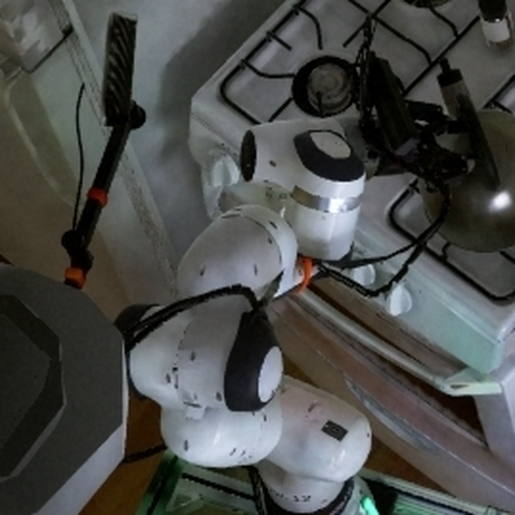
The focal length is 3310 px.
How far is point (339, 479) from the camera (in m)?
4.241
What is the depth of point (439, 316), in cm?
464.8
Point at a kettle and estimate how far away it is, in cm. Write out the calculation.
Location: (508, 201)
Endpoints: (494, 252), (505, 111)
Size in pixels = √((505 - 494)² + (252 - 111)²) = 141 px
Physical size ≈ 19.7 cm
Depth = focal length × physical size / size in pixels = 3310 × 19.7 / 141 = 462.5 cm
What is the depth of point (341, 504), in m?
4.446
